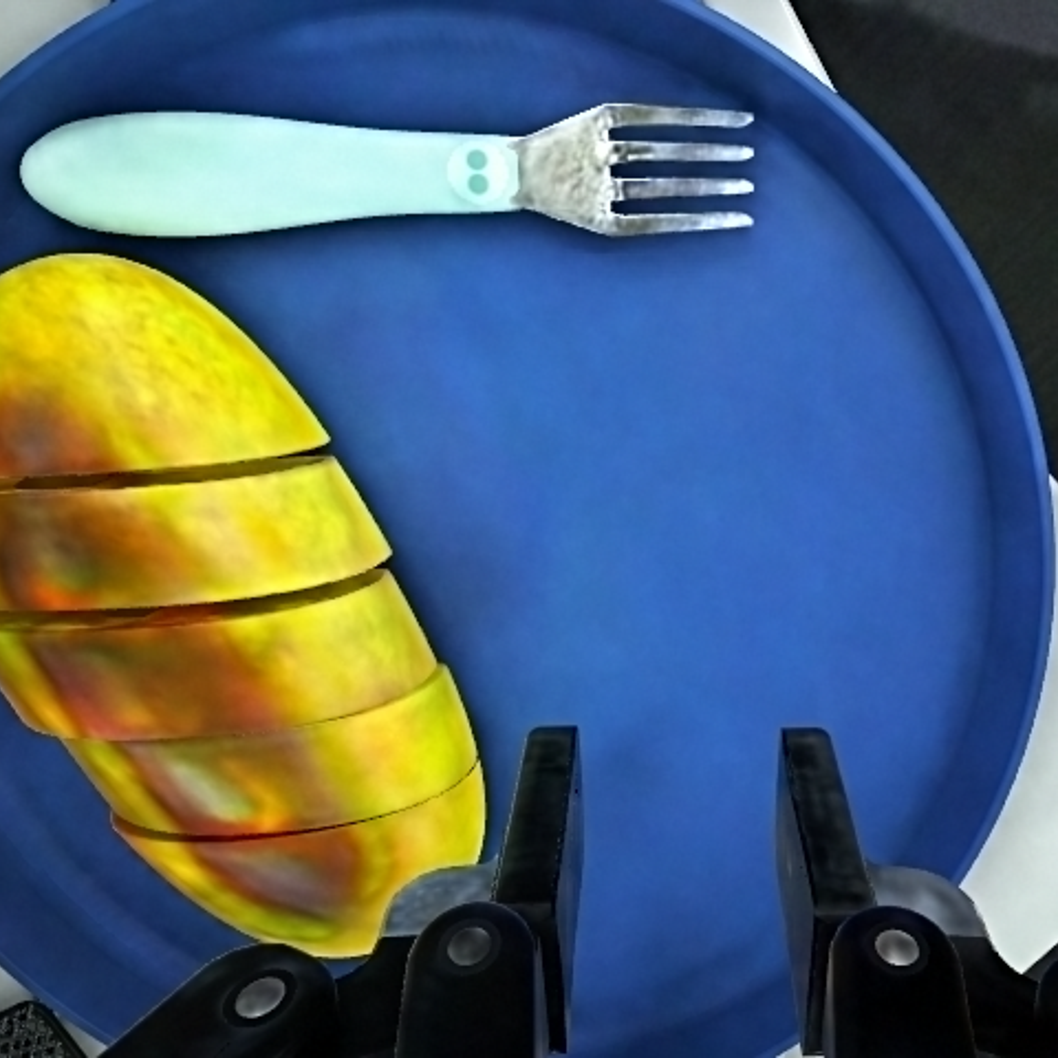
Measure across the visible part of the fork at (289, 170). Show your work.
Actual span ≈ 10.7 cm
Edge pixels: (19, 170), (610, 170)
Span in the image = 610 - 19 = 591 px
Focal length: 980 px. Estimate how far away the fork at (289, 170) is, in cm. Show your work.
Depth = focal length × actual span / span in the image = 980 × 10.7 / 591 = 17.7 cm
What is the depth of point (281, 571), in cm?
17.9
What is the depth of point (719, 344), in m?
0.200
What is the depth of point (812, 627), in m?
0.213
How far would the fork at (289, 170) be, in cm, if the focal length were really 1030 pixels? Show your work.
Depth = focal length × actual span / span in the image = 1030 × 10.7 / 591 = 18.6 cm
